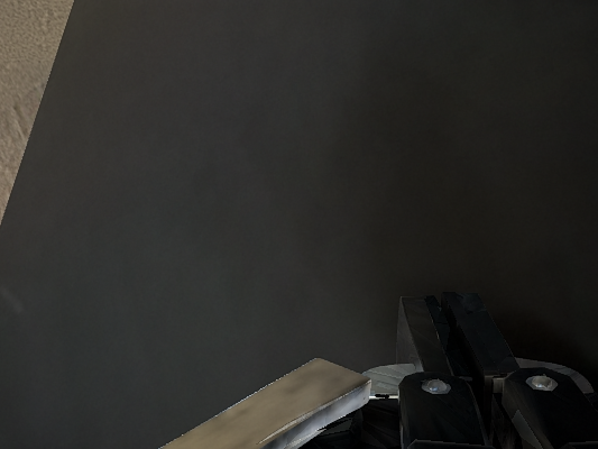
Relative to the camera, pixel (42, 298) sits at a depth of 11.6 inches.
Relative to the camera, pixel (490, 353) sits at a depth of 5.5 inches.
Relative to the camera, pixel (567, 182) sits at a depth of 7.4 inches.
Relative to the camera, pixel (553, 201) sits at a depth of 7.3 inches.
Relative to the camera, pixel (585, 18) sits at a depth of 8.5 inches.
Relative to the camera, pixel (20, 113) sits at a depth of 46.1 inches.
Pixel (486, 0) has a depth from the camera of 9.6 inches.
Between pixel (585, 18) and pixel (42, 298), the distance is 8.1 inches.
